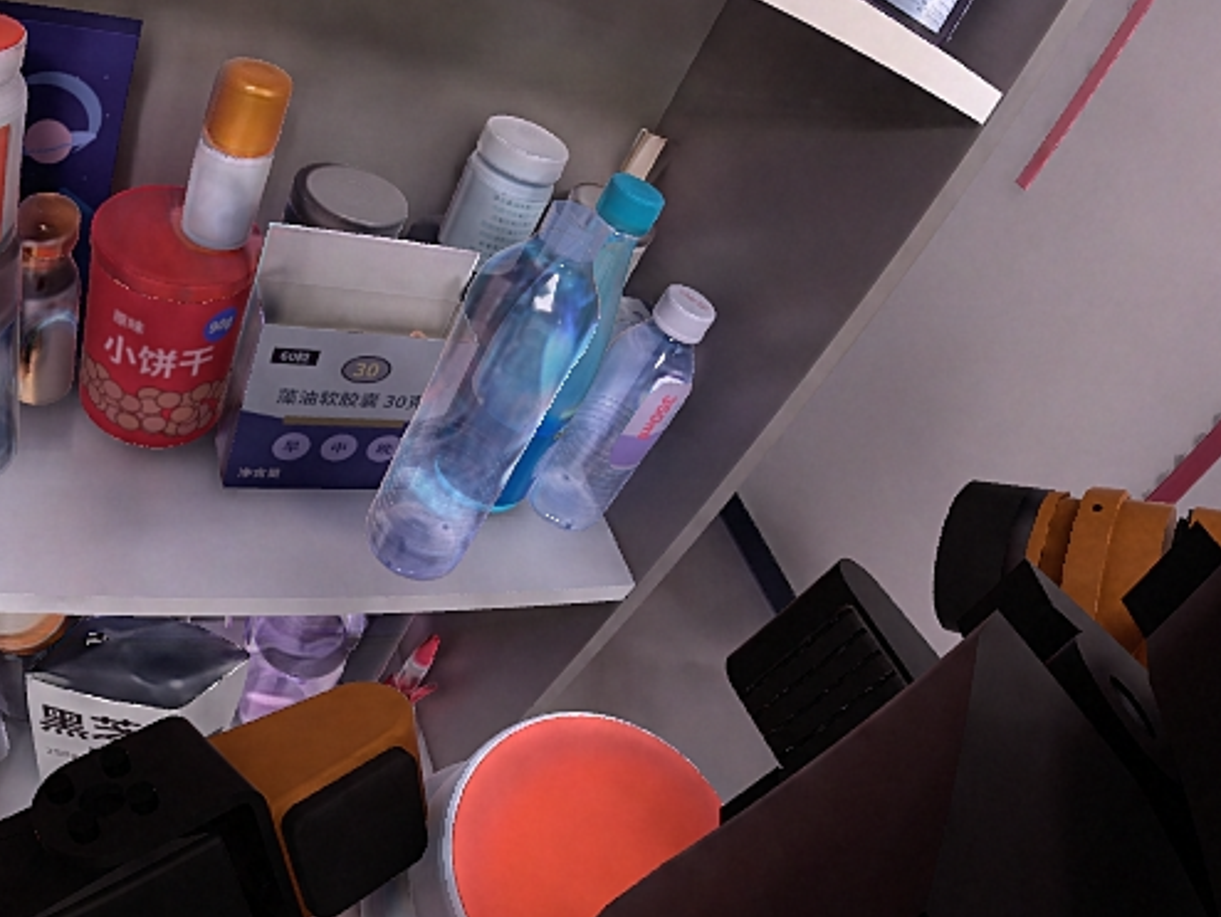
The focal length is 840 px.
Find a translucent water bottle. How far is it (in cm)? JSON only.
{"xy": [552, 290], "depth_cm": 35.1}
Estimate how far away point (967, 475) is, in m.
1.520
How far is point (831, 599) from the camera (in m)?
0.106
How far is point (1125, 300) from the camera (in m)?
1.241
